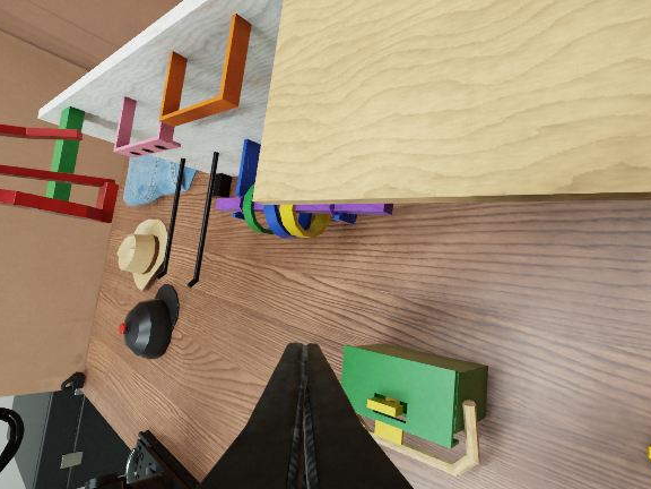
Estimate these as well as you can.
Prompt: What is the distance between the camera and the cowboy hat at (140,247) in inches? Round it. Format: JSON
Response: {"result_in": 30}

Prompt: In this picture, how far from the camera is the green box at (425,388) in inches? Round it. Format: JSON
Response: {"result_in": 12}

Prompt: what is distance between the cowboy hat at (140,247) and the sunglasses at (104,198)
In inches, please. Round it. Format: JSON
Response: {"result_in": 25}

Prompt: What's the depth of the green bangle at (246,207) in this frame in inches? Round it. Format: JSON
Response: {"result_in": 17}

